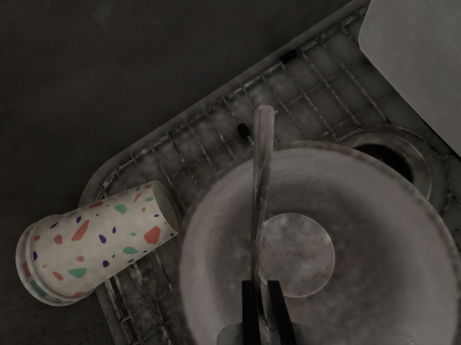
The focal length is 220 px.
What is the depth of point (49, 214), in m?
0.247
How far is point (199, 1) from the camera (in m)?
0.175
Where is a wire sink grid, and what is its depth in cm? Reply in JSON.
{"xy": [241, 130], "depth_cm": 25.8}
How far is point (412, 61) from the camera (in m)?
0.185
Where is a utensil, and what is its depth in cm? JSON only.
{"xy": [260, 140], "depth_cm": 11.9}
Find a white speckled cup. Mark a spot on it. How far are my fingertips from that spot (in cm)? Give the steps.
Where the fingertips would meet: at (259, 294), depth ~ 13.0 cm
White speckled cup: at (69, 257), depth ~ 18.5 cm
Ahead = object depth - fingertip depth = 18.5 - 13.0 = 5.5 cm
Right of the fingertips ~ -15.2 cm
Down from the fingertips ~ -0.1 cm
Total distance = sqrt(ahead**2 + right**2 + down**2) = sqrt(5.5**2 + (-15.2)**2 + (-0.1)**2) = 16.2 cm
